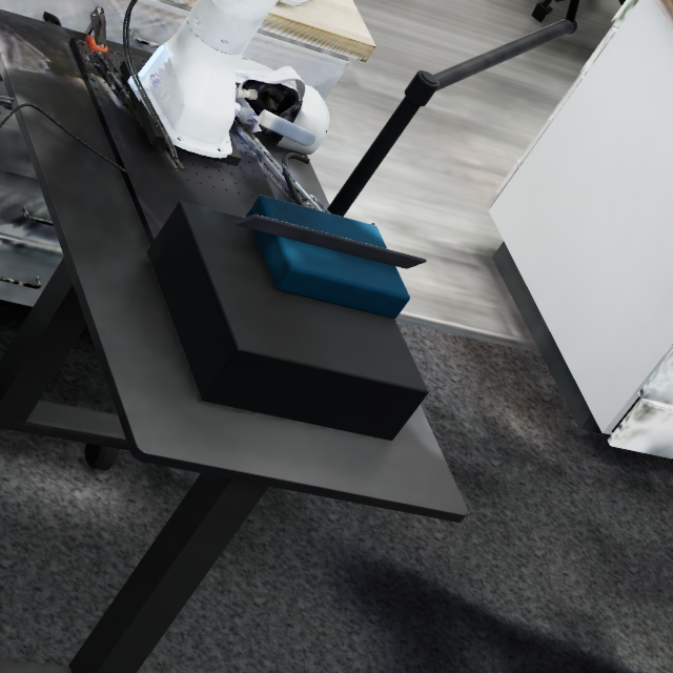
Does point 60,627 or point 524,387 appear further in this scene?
point 524,387

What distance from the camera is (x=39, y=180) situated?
397.4 centimetres

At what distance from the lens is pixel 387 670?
476.5cm

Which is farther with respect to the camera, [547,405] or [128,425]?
[547,405]

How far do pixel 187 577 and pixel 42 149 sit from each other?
717 mm

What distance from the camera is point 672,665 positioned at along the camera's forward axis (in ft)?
17.34

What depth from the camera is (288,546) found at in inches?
192.69

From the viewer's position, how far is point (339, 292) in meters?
3.88

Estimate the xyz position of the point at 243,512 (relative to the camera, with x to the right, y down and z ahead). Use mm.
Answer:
(-144, 273, 3910)

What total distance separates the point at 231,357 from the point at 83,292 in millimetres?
269

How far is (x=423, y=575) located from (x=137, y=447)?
1591 millimetres

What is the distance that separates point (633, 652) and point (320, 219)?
1656 mm

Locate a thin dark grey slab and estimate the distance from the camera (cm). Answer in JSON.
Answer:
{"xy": [325, 239], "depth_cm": 389.5}

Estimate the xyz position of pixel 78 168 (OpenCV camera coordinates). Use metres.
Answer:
(-0.412, -0.268, 4.033)

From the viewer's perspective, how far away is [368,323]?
3915 mm

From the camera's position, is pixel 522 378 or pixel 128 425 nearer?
pixel 128 425

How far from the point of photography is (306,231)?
3.87 meters

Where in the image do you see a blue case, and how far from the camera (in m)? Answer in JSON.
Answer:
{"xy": [366, 282], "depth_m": 3.901}

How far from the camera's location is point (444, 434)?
18.017 ft
